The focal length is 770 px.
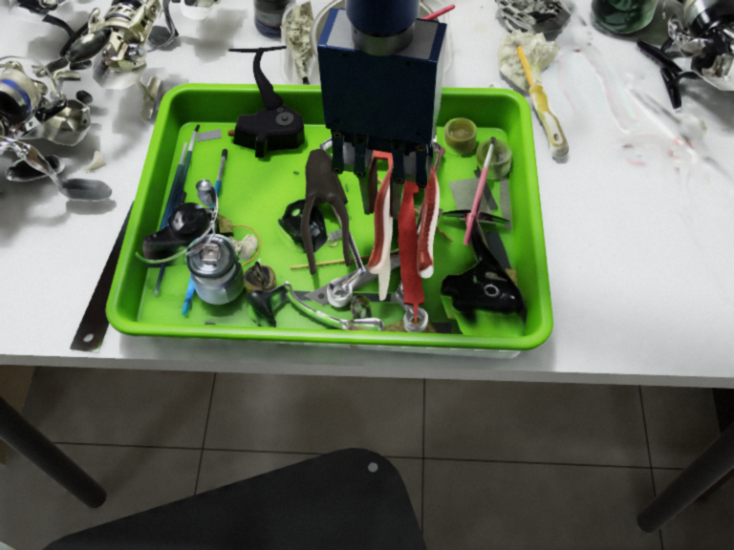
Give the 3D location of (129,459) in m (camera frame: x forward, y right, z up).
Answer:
(1.392, -0.429, -0.334)

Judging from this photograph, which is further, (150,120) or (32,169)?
(150,120)

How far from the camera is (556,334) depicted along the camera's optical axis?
2.211 ft

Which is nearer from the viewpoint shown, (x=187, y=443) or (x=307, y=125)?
(x=307, y=125)

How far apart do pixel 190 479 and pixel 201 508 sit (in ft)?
1.396

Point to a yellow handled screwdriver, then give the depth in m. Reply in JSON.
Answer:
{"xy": [542, 109], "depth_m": 0.788}

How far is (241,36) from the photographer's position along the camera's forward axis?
2.910ft

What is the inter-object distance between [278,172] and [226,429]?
77.2 centimetres

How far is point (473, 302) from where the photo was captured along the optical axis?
656 millimetres

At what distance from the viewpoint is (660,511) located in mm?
1203

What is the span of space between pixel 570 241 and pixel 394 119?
0.254 metres

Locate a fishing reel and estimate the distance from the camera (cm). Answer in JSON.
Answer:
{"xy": [134, 23], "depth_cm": 75.7}

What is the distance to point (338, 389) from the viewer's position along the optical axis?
57.14 inches

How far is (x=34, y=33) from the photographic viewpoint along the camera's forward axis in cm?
90.1

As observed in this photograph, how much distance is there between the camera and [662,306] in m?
0.685

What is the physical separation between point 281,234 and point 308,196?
44 millimetres

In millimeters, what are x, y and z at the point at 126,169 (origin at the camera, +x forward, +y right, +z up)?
(788, -246, 108)

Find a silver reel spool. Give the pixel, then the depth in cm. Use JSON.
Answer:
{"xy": [216, 259], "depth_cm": 65.8}

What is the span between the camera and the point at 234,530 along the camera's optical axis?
0.948m

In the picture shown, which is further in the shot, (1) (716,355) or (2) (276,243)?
(2) (276,243)
